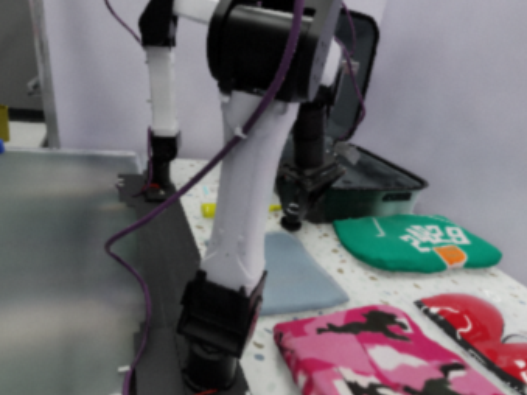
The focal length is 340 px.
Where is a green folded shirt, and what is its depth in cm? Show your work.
Position in the image: (397, 232)
Opposite edges: (339, 239), (497, 247)
Size in the image = sqrt((497 - 339)^2 + (247 - 239)^2) = 158 px
True size ≈ 38.2 cm
Depth = focal length * true size / size in the image = 340 * 38.2 / 158 = 82.2 cm
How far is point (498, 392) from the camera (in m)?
0.427
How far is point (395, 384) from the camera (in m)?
0.420
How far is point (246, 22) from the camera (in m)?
0.267
